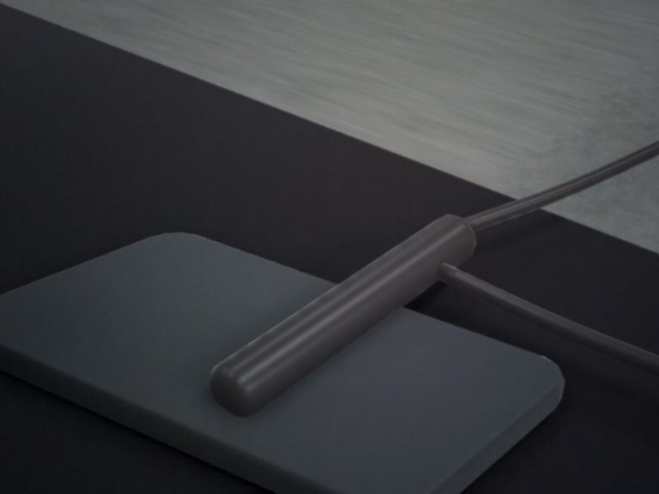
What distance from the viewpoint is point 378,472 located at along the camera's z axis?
12.3 centimetres

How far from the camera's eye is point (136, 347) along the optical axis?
0.15m

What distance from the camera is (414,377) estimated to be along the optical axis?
0.455ft

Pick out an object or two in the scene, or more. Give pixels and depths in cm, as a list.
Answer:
- flat grey slab [107,329]: 15.0 cm

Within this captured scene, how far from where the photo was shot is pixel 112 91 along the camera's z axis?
0.824 ft

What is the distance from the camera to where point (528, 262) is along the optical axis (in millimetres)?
178

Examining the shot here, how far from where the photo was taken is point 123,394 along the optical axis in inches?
5.40

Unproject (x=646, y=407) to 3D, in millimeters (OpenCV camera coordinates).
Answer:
(56, 28, 142)

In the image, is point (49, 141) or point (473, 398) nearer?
point (473, 398)

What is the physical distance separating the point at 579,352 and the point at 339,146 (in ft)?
0.31

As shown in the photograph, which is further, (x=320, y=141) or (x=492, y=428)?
(x=320, y=141)

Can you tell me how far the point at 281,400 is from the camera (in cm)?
13.5

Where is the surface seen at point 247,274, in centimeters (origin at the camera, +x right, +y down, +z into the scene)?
(-1.6, 0.5, 16.3)

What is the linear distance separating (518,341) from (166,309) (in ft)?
0.22

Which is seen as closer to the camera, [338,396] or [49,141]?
[338,396]

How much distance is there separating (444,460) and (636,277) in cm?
7.3

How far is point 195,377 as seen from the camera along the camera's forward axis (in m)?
0.14

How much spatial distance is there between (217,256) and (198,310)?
0.02 m
